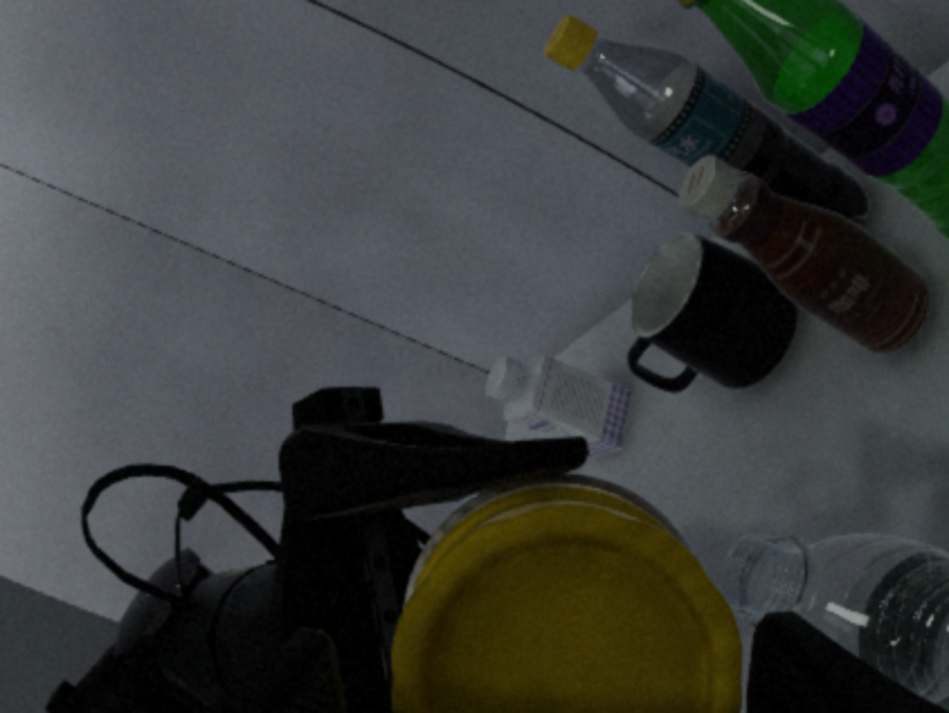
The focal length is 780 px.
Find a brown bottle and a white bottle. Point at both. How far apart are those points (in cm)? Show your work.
Brown bottle: at (824, 266), depth ≈ 38.4 cm
White bottle: at (558, 385), depth ≈ 66.6 cm
Offset in the image plane ≈ 15.0 cm
Depth offset = 66.6 − 38.4 = 28.2 cm
Distance = √(offset in the image plane² + depth offset²) = √(15.0² + 28.2²) = 31.9 cm
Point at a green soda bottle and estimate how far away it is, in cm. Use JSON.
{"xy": [830, 93], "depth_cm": 30.9}
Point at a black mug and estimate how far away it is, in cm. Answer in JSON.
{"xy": [716, 304], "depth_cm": 50.1}
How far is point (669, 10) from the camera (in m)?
0.49
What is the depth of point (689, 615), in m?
0.10
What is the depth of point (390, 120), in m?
0.62
